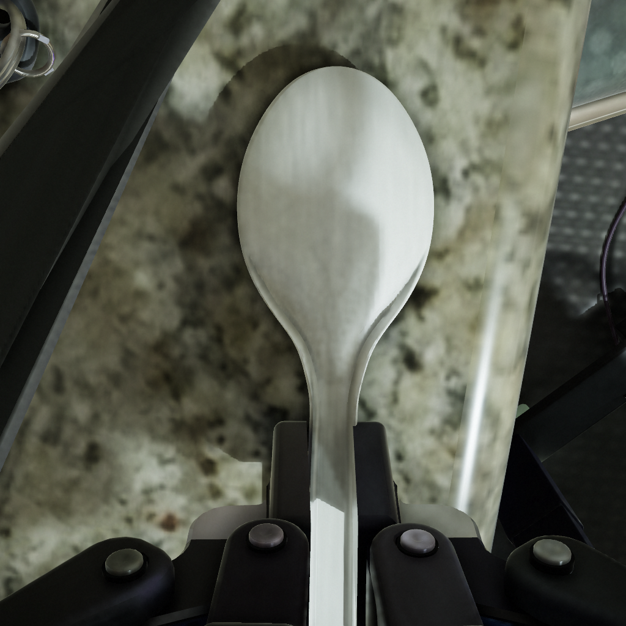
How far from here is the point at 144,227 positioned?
15.1 cm

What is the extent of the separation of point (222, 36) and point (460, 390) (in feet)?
0.282

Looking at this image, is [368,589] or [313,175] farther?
[313,175]

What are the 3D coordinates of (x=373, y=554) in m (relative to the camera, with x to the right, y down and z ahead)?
(0.008, 0.034, 0.104)

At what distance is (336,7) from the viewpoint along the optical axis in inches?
5.55

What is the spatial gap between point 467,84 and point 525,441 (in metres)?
1.018

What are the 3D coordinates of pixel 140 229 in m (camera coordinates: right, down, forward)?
(-0.035, -0.017, 0.151)

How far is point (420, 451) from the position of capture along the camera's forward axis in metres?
0.162

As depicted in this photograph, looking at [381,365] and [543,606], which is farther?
[381,365]

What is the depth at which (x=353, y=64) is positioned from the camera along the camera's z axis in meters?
0.144

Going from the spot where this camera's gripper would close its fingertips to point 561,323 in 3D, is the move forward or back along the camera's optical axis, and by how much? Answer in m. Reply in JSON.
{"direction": "forward", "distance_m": 1.001}

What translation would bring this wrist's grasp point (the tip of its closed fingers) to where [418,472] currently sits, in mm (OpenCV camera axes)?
(19, 4, 13)

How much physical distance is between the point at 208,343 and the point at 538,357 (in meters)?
1.076

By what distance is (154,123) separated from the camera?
0.146m

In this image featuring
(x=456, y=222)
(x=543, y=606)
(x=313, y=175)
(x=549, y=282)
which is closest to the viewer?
(x=543, y=606)

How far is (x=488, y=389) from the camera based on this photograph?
160 millimetres

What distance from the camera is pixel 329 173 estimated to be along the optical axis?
0.129 metres

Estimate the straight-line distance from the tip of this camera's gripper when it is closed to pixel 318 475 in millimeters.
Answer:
4

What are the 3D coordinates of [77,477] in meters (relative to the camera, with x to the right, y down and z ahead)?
(-0.052, 0.036, 0.165)

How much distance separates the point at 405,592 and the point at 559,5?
0.363 ft

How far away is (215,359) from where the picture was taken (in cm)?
15.8

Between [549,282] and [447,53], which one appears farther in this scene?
[549,282]

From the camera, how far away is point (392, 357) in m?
0.157

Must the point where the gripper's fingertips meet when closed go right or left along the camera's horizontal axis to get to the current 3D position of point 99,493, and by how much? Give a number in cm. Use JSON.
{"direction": "left", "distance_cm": 5.1}

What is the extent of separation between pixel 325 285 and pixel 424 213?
0.075ft

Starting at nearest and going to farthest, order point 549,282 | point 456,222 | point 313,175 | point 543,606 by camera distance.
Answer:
1. point 543,606
2. point 313,175
3. point 456,222
4. point 549,282

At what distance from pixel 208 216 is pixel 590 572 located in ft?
0.311
